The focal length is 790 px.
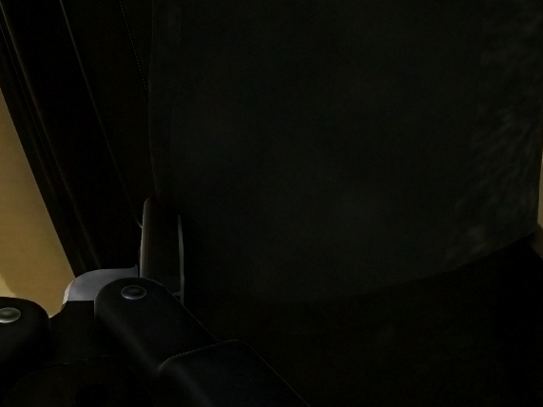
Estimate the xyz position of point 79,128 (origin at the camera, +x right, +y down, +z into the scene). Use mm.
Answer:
(-74, -29, 296)

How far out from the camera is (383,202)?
0.463 feet

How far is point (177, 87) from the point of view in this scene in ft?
0.448

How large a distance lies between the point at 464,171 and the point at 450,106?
0.012 metres

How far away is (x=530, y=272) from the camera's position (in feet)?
0.482

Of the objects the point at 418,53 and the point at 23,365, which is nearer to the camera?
the point at 23,365

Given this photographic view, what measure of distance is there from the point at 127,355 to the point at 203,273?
4.8 centimetres

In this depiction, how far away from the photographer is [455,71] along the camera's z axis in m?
0.137

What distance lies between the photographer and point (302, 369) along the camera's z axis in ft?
0.516

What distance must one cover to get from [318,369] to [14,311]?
6.8 centimetres

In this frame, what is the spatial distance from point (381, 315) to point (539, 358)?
0.091ft

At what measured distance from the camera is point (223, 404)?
0.292 ft

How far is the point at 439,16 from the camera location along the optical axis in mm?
133

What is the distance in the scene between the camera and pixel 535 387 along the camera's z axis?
0.144 m

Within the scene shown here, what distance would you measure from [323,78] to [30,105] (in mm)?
162

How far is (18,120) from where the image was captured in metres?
0.261

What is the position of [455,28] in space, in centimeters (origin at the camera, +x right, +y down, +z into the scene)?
(3.0, -2.9, 13.4)

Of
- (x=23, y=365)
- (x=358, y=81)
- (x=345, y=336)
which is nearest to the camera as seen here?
(x=23, y=365)

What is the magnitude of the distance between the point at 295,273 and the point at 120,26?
18.0 cm

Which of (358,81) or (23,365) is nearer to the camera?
(23,365)

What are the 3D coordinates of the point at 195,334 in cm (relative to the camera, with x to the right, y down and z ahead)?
(-1.0, 1.8, 10.8)

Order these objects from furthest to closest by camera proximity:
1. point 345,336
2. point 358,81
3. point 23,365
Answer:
point 345,336, point 358,81, point 23,365
